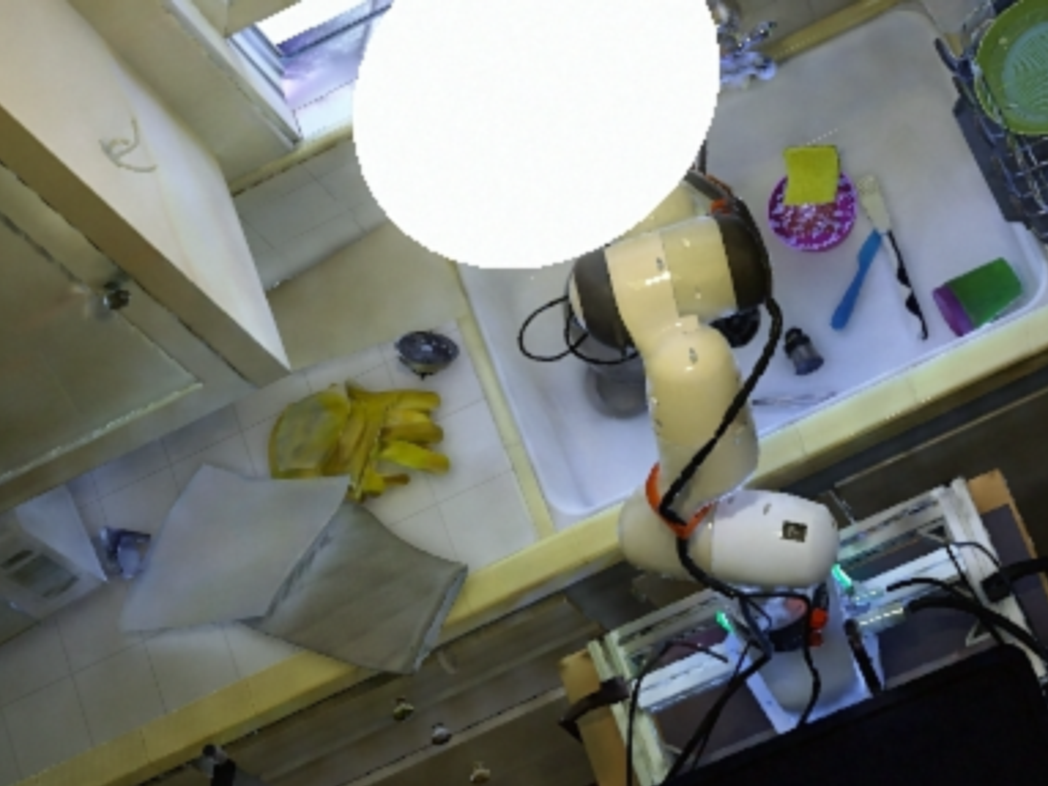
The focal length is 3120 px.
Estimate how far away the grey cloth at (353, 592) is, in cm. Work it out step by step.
Real span ≈ 18.3 cm
Edges: (323, 653), (386, 529)
Span in the image = √((386 - 323)² + (653 - 529)²) = 139 px
Depth = focal length · real span / span in the image = 3120 · 18.3 / 139 = 410.8 cm
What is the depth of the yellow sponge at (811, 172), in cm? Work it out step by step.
Real span ≈ 7.6 cm
Edges: (811, 145), (811, 201)
Span in the image = 201 - 145 = 56 px
Depth = focal length · real span / span in the image = 3120 · 7.6 / 56 = 423.4 cm
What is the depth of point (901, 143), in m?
4.227
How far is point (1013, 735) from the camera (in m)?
3.556
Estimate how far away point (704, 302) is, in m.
3.322
